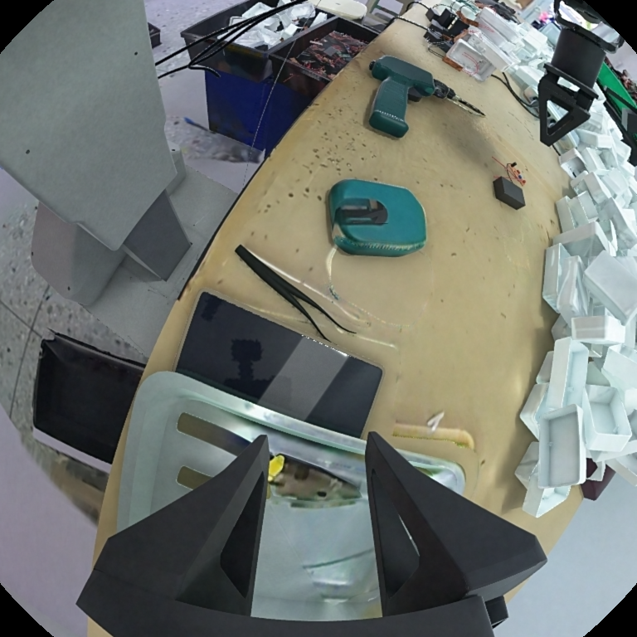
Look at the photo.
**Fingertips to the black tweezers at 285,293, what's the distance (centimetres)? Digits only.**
13.4

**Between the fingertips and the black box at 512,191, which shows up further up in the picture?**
the black box at 512,191

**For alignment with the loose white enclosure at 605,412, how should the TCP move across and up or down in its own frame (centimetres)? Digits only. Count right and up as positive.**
[35.7, -9.8]

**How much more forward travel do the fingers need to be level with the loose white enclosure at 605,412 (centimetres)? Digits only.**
7.5

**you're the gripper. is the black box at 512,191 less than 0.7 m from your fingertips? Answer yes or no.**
yes

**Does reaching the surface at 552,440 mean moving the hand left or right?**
right

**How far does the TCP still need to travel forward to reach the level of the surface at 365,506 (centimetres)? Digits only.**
6.4

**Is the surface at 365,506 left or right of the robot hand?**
right

